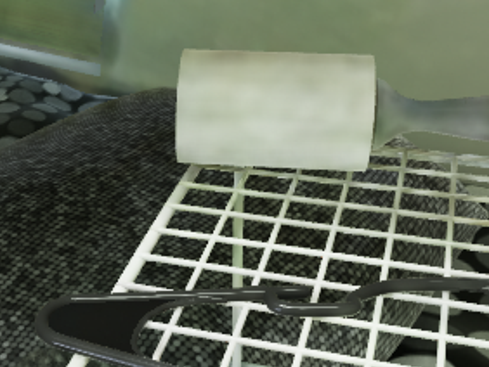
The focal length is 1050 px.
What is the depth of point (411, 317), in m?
0.968
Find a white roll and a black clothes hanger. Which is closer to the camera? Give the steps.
White roll: pixel (312, 115), depth ≈ 53.6 cm
Black clothes hanger: pixel (115, 328), depth ≈ 43.1 cm
Comparison: 43.1 < 53.6
Closer to the camera: black clothes hanger
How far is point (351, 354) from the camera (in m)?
0.870
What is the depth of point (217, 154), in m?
0.558
